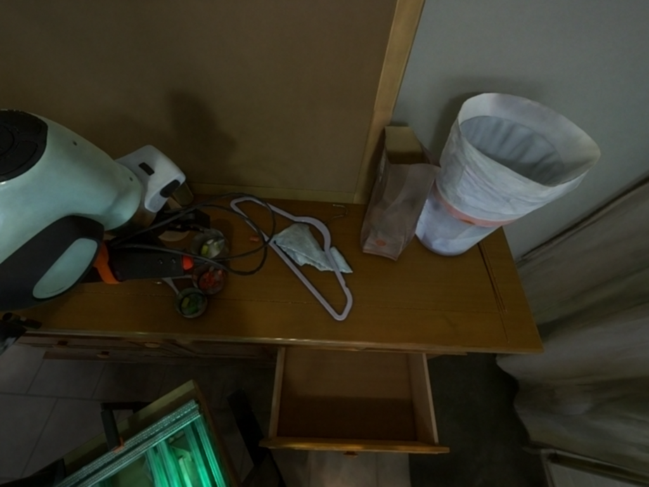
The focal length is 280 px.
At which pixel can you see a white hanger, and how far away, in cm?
(322,228), 74.6 cm

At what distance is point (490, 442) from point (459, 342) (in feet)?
3.415

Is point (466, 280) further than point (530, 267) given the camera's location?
No

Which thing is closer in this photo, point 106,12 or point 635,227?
point 106,12

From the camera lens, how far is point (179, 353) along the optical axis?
119.8cm

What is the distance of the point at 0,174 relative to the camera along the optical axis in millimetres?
208

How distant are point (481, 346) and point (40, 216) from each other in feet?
2.502

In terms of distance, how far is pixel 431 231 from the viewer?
2.271 ft

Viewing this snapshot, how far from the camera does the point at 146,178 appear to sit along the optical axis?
360mm

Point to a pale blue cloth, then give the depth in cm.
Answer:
(308, 246), 69.9 cm

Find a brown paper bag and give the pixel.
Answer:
(386, 234)

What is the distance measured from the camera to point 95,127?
0.622 metres

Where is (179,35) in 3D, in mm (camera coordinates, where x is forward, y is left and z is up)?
(471, 246, 351)

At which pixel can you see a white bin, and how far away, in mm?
(522, 137), 587 mm

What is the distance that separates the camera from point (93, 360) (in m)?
1.277

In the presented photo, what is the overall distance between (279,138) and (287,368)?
2.601 feet

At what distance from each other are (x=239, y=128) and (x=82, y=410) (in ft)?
4.867

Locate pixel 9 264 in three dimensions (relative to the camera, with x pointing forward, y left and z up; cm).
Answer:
(23.4, 26.5, -1.8)

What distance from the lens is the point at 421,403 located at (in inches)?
35.69

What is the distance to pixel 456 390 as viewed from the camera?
53.99 inches

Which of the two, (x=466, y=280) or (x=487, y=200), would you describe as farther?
(x=466, y=280)

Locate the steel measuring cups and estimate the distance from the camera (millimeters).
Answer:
(179, 302), 626 millimeters
